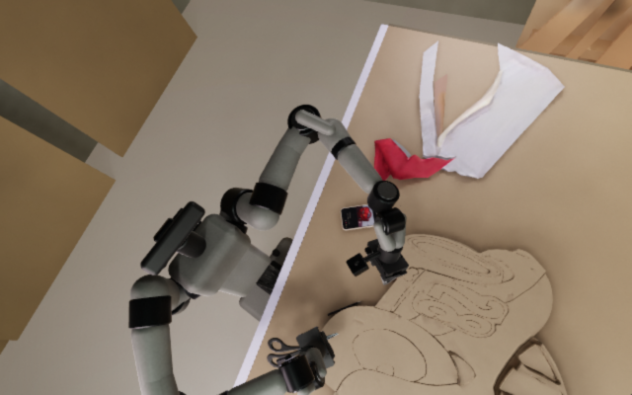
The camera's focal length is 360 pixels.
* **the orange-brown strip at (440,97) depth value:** 132 cm.
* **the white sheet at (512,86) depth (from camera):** 128 cm.
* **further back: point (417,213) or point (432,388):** Point (417,213).
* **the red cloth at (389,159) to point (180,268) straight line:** 75 cm.
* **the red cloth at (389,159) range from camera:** 124 cm.
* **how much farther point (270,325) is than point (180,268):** 24 cm.
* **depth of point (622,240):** 104 cm.
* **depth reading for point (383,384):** 100 cm.
